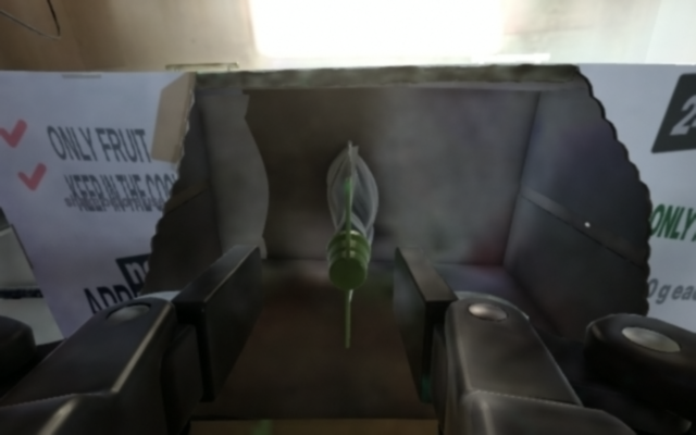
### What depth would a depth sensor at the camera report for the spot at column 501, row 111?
Approximately 20.5cm.

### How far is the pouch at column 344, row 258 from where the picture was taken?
Somewhere near 9.9cm.

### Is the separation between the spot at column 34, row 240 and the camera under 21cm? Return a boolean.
true

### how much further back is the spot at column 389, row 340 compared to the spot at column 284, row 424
by 5.1cm

